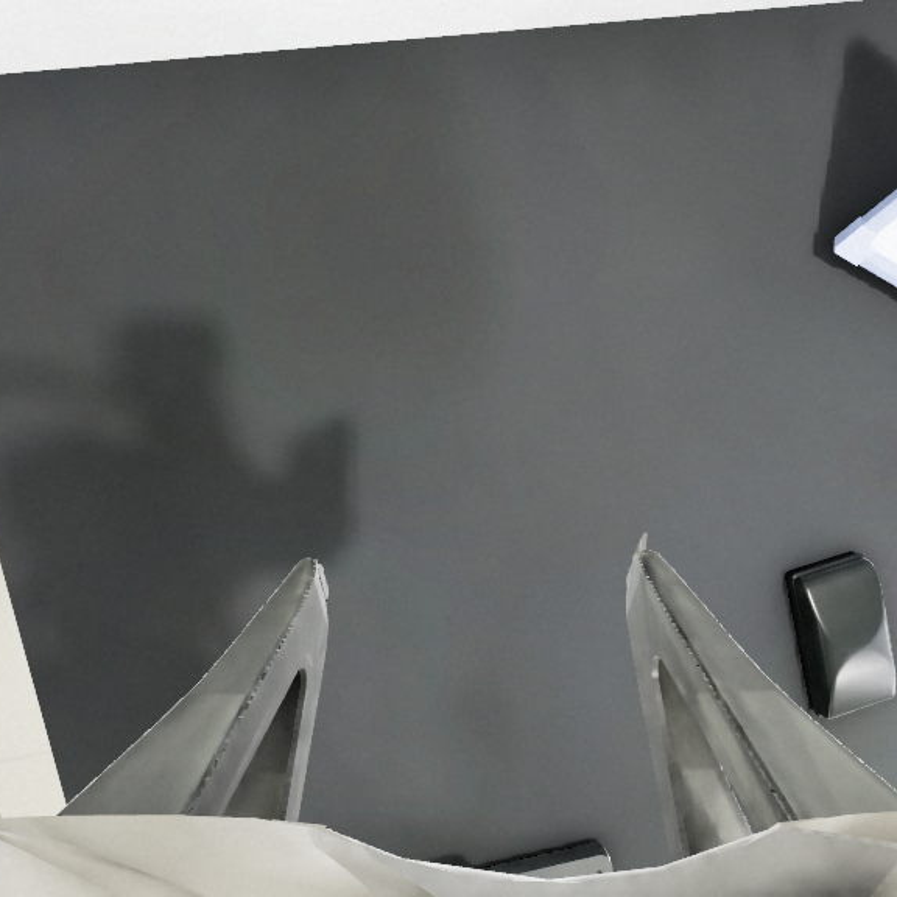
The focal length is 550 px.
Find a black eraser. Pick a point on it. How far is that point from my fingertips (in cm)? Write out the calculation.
Where the fingertips would meet: pixel (477, 573), depth ≈ 11.2 cm
Black eraser: pixel (866, 670), depth ≈ 37.1 cm
Ahead = object depth - fingertip depth = 37.1 - 11.2 = 25.9 cm
Right of the fingertips ≈ 26.3 cm
Down from the fingertips ≈ 12.4 cm
Straight-line distance = sqrt(ahead^2 + right^2 + down^2) = sqrt(25.9^2 + 26.3^2 + 12.4^2) = 38.9 cm
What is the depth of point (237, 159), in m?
0.311
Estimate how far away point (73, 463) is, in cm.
32.1
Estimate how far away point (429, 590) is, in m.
0.354
